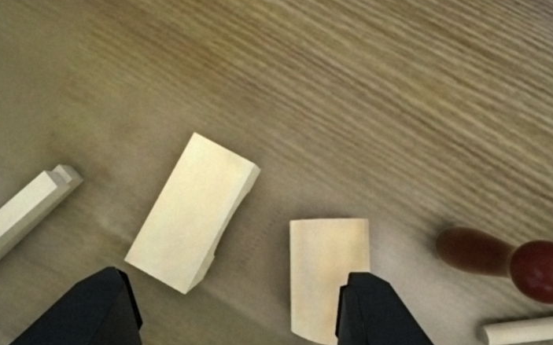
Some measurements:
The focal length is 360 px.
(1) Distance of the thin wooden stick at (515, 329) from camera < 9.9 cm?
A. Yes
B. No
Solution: B.
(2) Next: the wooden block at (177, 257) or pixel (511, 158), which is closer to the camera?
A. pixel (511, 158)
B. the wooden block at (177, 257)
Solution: B.
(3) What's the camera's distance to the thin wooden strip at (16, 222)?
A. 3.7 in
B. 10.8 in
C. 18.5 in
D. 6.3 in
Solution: D.
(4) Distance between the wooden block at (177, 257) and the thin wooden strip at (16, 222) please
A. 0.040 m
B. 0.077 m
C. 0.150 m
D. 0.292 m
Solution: B.
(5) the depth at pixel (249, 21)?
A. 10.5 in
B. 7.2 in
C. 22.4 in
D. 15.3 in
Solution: B.
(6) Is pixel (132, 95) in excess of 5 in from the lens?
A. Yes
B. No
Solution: A.
